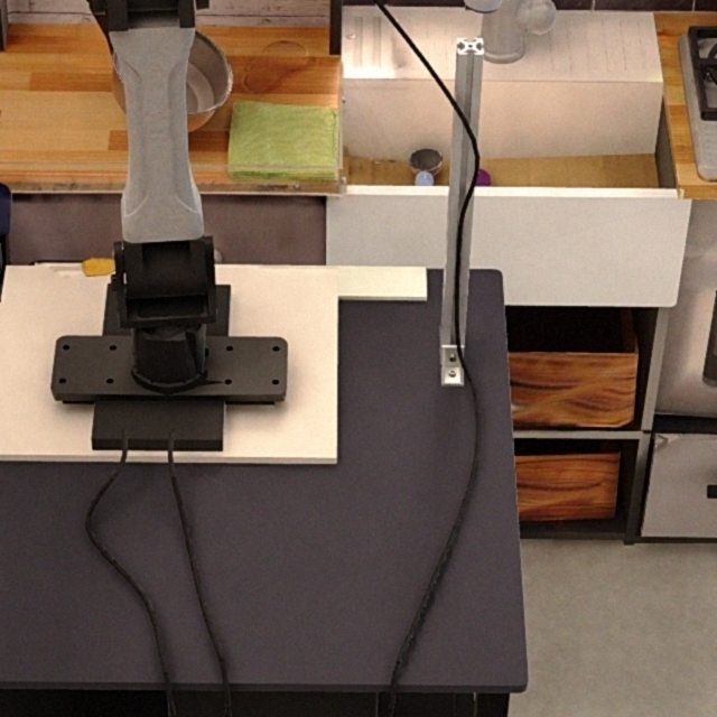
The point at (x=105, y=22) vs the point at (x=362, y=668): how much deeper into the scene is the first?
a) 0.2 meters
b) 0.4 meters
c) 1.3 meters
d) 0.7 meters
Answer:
b
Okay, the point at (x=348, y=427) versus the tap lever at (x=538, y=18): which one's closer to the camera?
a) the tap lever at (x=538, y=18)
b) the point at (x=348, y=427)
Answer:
b
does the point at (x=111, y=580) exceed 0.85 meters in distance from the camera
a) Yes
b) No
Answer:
a
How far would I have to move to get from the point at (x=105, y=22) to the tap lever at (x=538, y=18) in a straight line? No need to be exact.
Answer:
0.4 meters
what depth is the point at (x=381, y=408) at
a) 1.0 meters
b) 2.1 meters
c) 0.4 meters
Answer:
b
